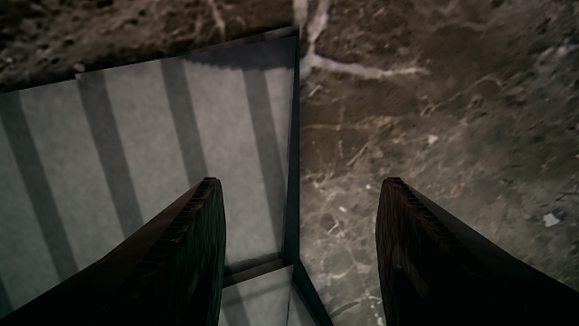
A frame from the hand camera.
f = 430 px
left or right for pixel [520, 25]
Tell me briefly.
Right.
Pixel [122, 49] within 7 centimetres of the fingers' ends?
no
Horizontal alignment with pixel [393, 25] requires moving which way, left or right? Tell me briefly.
right
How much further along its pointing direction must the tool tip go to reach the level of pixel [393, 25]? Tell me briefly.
Still 8.8 centimetres.
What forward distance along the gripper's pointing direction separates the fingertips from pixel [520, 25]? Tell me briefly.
That'd be 9.5 centimetres.
